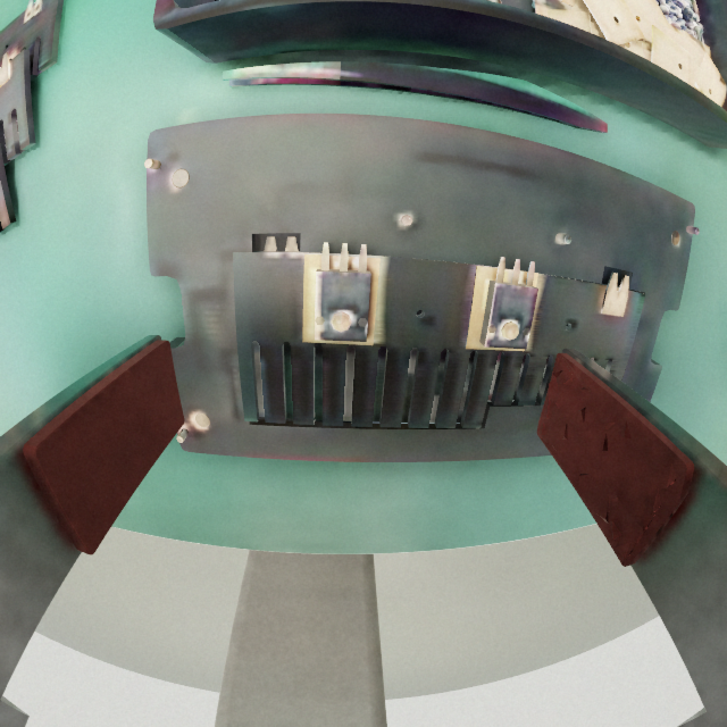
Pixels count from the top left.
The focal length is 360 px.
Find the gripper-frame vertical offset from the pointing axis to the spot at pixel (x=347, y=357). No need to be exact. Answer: 0.01 m down
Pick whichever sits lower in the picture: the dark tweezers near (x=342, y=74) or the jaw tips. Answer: The jaw tips
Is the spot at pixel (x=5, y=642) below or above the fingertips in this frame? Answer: Below
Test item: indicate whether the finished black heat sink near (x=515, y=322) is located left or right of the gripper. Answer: Right
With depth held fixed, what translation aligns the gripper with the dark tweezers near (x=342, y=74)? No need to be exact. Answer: 0.01 m left, 0.08 m up
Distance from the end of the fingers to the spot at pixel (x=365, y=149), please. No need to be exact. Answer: About 0.07 m
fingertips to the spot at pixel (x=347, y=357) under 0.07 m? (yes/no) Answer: Yes
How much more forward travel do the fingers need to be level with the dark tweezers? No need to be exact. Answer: About 0.04 m
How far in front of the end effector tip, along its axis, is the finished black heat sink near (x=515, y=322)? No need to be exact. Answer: About 0.04 m
